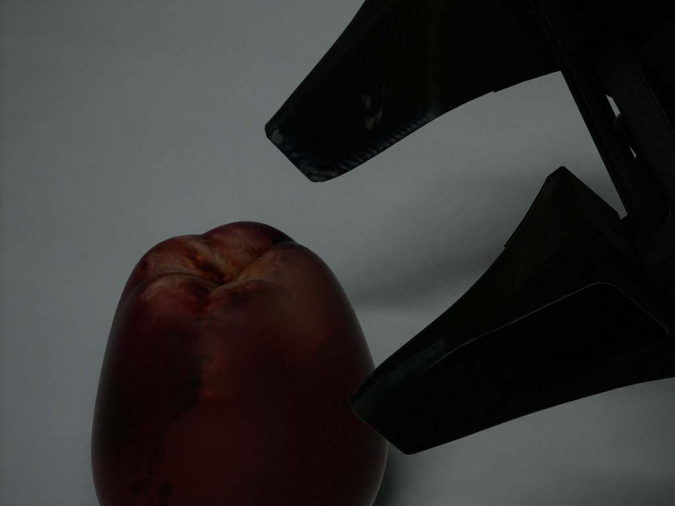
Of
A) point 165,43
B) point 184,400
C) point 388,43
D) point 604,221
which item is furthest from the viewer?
point 165,43

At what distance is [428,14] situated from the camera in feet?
2.18

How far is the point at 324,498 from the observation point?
64.1 cm

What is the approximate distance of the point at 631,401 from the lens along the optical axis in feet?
2.29

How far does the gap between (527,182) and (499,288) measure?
0.20 metres

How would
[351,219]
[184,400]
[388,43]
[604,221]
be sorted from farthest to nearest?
1. [351,219]
2. [388,43]
3. [184,400]
4. [604,221]

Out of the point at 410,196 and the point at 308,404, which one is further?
the point at 410,196

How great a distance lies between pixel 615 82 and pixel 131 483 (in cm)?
15.1

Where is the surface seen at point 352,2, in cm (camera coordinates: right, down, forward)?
(0.5, -7.8, 85.0)

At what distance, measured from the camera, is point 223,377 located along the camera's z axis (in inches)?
24.56

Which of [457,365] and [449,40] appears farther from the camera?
[449,40]

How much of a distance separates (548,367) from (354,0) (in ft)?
0.91

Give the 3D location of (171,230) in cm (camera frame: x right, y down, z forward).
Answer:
(-4.7, -0.6, 77.6)

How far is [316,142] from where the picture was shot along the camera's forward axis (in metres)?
0.68

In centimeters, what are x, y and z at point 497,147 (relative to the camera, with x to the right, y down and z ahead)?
(4.6, -3.0, 78.5)

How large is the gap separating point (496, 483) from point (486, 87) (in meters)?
0.10

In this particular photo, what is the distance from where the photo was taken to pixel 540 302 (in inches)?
22.49

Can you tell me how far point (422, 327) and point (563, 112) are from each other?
97 mm

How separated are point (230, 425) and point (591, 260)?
0.11m

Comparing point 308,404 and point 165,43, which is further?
point 165,43

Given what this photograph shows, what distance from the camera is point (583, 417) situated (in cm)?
69.7

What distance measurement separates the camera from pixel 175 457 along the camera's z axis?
63.1 centimetres

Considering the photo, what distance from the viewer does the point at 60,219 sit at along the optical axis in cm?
78.6
